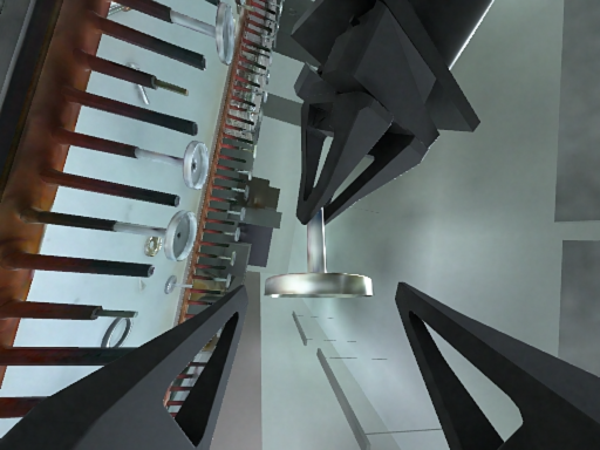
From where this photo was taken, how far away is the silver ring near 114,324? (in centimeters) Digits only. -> 40.7
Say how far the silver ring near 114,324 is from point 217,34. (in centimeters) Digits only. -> 59.1
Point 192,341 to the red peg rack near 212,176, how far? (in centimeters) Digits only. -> 89.7
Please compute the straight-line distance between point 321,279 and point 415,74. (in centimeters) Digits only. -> 10.0
